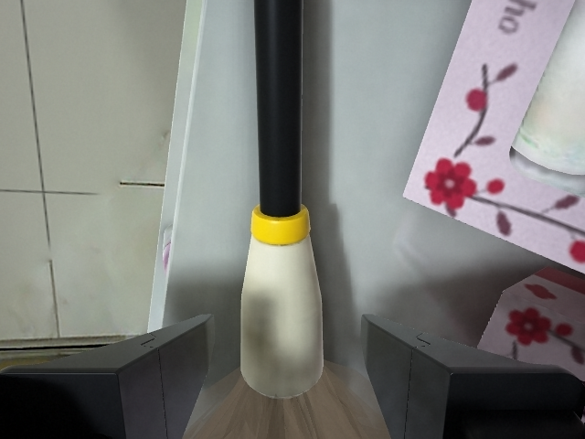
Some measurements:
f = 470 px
- please estimate depth for the spot at pixel [96, 432]
(Unit: mm)
- Around 100 mm.
- Which sits in front relative to the camera, the spot at pixel [309, 256] or the spot at pixel [576, 299]?
- The spot at pixel [309, 256].
- So which is further, the spot at pixel [485, 363] or the spot at pixel [265, 144]?
- The spot at pixel [265, 144].
- When you look at this photo, can you tell me which of the two, the spot at pixel [255, 339] or the spot at pixel [22, 388], is positioned farther away from the camera that took it?
- The spot at pixel [255, 339].
- Estimate the true distance between the spot at pixel [22, 388] and the spot at pixel [255, 339]. (Unit: mm)
- Around 83 mm.
- Compute the norm of the vector from the spot at pixel [309, 256] to the spot at pixel [265, 144]. (Unit: mm)
- Around 42 mm.
